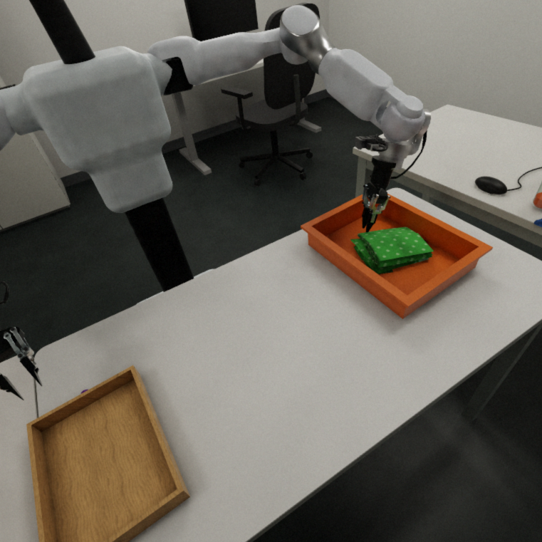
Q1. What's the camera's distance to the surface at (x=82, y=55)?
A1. roughly 0.799 m

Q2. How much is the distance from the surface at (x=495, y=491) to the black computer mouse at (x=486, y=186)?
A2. roughly 1.007 m

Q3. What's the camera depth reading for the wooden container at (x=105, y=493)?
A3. roughly 0.593 m

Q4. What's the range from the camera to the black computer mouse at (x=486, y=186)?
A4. roughly 1.061 m

